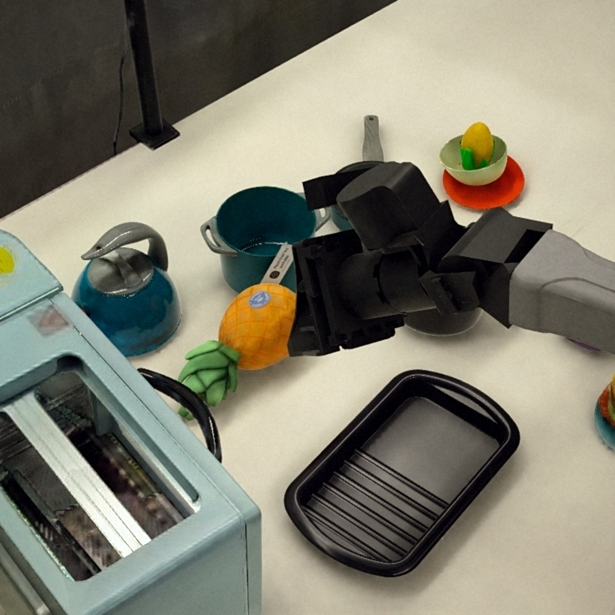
Straight-line distance, the yellow toy food at (476, 154) to the oven tray at (390, 495)?
1: 0.48 m
2: 0.80 m
3: 0.17 m
4: 0.29 m
Answer: 1: 0.48 m
Straight-line distance, the spot at pixel (258, 548) to the kettle at (144, 327)?
1: 0.84 m
2: 0.39 m
3: 1.79 m
Answer: 2: 0.39 m
Straight-line distance, the spot at pixel (254, 311) to the kitchenware at (124, 272)?
1: 0.06 m
2: 0.15 m
3: 0.10 m
4: 0.04 m
Answer: 2: 0.15 m
Straight-line distance, the spot at pixel (178, 282) to the spot at pixel (307, 426)?
1: 0.13 m
2: 0.50 m
3: 0.26 m
4: 0.07 m
Answer: 3: 0.26 m
Straight-line distance, the spot at pixel (207, 329) to the spot at pixel (130, 98)?
1: 1.00 m
2: 0.60 m
Answer: 1: 1.00 m
depth of the kitchenware at (124, 272)
1: 2.67 m
2: 4.96 m
3: 1.43 m
4: 9.24 m
Answer: 3: 1.43 m
How far does the camera sit from the yellow toy food at (476, 154)?
1: 14.50 m
2: 6.97 m
3: 1.61 m
4: 3.35 m
Answer: 3: 1.61 m
What depth would a depth sensor at the camera report for the spot at pixel (207, 329)?
1: 1.49 m
2: 5.29 m
3: 2.81 m
4: 0.79 m
Answer: 1: 1.49 m
